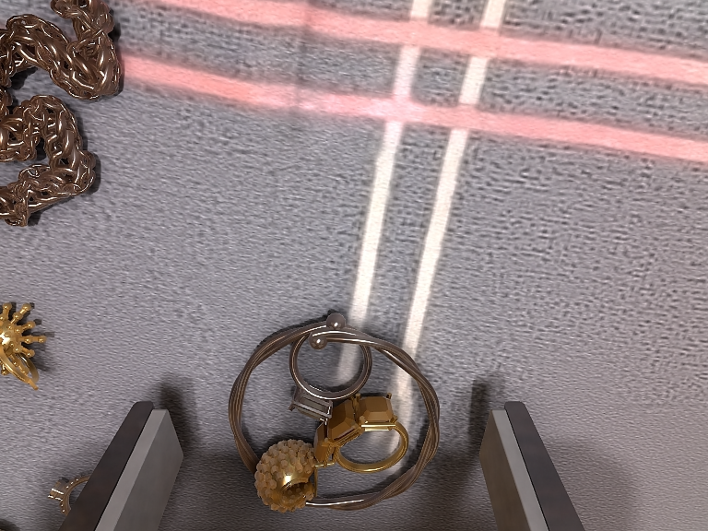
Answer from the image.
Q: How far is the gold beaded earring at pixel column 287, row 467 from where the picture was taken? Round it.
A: 10 centimeters.
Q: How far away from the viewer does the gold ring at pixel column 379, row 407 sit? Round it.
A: 10 centimeters.
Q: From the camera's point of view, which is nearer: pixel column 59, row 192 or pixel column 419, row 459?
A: Pixel column 59, row 192.
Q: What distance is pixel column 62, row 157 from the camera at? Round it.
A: 9 centimeters.
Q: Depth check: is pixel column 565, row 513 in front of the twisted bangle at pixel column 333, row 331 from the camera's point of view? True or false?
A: True.
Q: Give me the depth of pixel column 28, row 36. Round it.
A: 8 centimeters.
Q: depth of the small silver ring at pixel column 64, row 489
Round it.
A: 12 centimeters.
